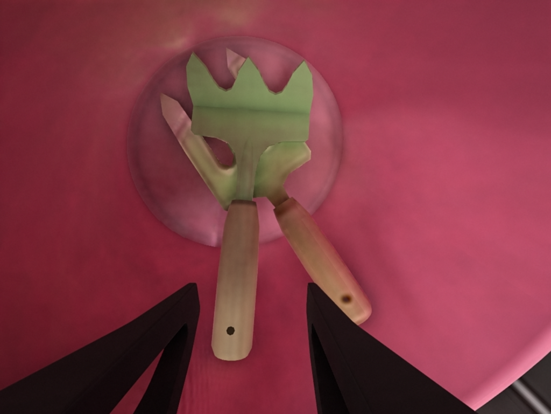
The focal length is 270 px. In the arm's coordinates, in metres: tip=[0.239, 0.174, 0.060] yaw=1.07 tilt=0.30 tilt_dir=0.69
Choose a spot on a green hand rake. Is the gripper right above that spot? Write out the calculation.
Green hand rake: pixel (246, 123)
Where the gripper would land: (235, 230)
Offset right in the image ≈ 0.016 m
Offset up in the image ≈ 0.045 m
Image right, in the arm's axes = (cos(yaw), sin(yaw)) = (cos(1.07), sin(1.07)) = (0.480, 0.877)
Image up, in the arm's axes = (-sin(yaw), cos(yaw)) = (-0.877, 0.480)
Move = offset right × image right + offset up × image up = 0.016 × (0.480, 0.877) + 0.045 × (-0.877, 0.480) = (-0.032, 0.036) m
Goal = tip + move = (0.239, 0.174) + (-0.032, 0.036) = (0.207, 0.210) m
Length of the move = √((-0.032)² + 0.036²) = 0.048 m
Lined up (within 0.02 m)? 0.048 ≥ 0.02, so no
